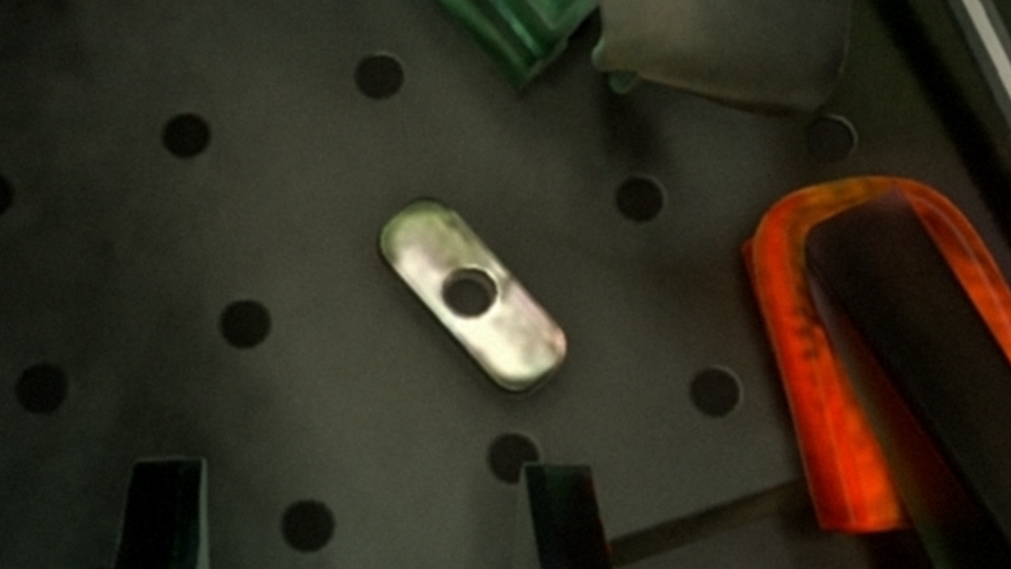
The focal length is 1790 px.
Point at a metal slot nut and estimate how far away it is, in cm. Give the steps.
Pixel: (520, 353)
Edges: (393, 214), (545, 381)
Apparent size = √((545 - 393)² + (381 - 214)²) = 226 px
Actual size ≈ 2.7 cm
Distance from the camera = focal length × actual size / apparent size = 1790 × 2.7 / 226 = 21.4 cm
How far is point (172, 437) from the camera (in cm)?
21.4
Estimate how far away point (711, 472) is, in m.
0.212
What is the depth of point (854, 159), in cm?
22.5
